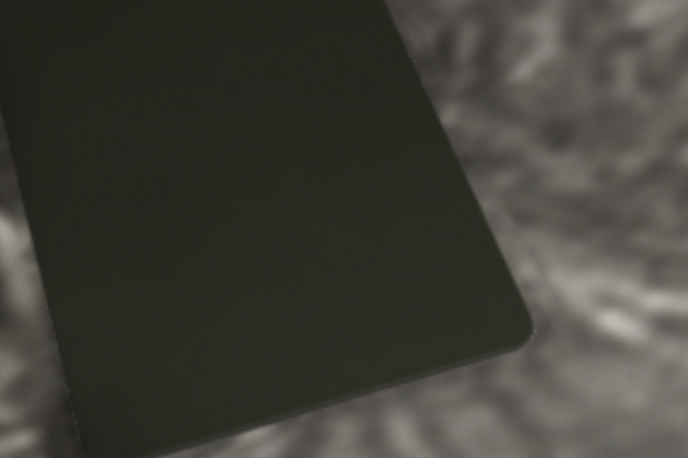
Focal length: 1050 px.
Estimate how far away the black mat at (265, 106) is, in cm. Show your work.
Actual span ≈ 13.5 cm
Edges: (15, 169), (417, 69)
Apparent span = sqrt((417 - 15)^2 + (169 - 69)^2) = 414 px
Depth = focal length * actual span / apparent span = 1050 * 13.5 / 414 = 34.2 cm
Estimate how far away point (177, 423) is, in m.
0.30
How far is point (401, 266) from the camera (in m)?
0.32
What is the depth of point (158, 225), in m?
0.32
